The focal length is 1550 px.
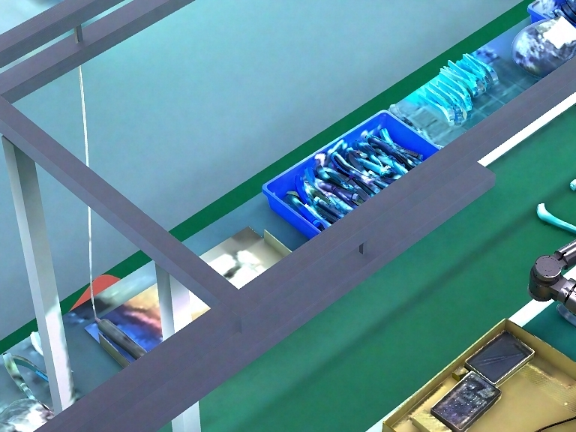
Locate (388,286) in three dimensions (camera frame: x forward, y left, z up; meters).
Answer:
(3.935, -0.255, -0.180)

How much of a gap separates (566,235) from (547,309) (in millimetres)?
273

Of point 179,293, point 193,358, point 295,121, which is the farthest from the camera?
point 295,121

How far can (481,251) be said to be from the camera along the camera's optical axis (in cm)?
401.7

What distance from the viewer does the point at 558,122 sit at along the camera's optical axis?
436.1cm

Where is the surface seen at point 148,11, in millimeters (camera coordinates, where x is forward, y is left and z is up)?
(3198, 289, 422)

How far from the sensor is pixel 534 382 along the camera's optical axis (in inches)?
145.68

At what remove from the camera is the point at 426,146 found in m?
4.204

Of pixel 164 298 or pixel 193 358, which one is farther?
pixel 164 298

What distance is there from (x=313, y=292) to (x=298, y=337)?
46.39 inches

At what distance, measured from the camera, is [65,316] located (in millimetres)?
3865

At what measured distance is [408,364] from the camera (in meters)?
3.759

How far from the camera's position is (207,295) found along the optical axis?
8.338 ft

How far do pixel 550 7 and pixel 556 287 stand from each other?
1.356m

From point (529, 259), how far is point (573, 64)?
3.769 feet

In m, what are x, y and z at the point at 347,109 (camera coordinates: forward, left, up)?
(5.550, -0.214, 0.383)

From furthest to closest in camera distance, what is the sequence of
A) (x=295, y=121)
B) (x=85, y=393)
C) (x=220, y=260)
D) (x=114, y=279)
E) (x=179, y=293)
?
(x=295, y=121), (x=114, y=279), (x=220, y=260), (x=85, y=393), (x=179, y=293)

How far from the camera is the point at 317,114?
5.532m

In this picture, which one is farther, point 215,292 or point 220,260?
point 220,260

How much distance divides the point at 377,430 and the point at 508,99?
1235 millimetres

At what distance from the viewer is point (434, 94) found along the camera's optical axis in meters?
4.371

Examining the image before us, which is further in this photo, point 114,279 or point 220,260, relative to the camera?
point 114,279

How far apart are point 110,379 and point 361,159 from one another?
6.202 ft
